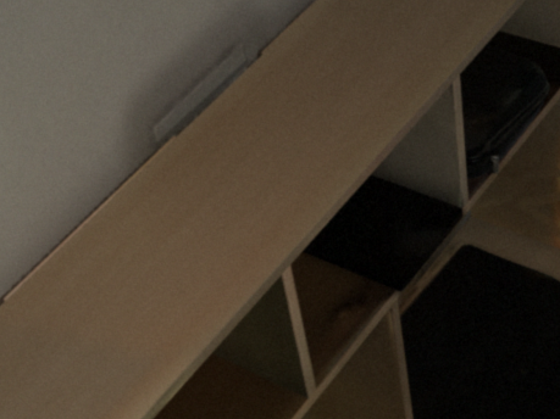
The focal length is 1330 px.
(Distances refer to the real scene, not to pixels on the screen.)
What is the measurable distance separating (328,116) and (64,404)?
0.52 meters

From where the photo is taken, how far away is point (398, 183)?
1980 millimetres

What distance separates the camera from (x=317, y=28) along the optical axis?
1.84 meters

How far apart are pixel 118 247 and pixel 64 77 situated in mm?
212

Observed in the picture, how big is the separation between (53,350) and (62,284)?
10.0 centimetres

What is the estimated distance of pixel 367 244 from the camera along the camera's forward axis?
1.89m

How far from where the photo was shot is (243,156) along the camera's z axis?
1669mm

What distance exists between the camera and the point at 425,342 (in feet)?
7.76

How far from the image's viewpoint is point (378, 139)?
1655mm

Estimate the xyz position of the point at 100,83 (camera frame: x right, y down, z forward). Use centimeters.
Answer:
(-21.9, -15.4, 163.1)

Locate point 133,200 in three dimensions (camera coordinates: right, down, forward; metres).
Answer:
(-0.180, -0.011, 1.641)

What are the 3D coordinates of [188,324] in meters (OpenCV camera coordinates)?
(-0.101, 0.128, 1.478)

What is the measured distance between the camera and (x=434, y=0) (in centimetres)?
184.7

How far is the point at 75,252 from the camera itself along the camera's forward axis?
158.9cm

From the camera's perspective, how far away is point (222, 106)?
174.8 cm

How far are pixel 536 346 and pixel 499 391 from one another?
120mm

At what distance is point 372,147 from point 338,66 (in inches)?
6.92

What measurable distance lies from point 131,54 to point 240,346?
0.40 metres
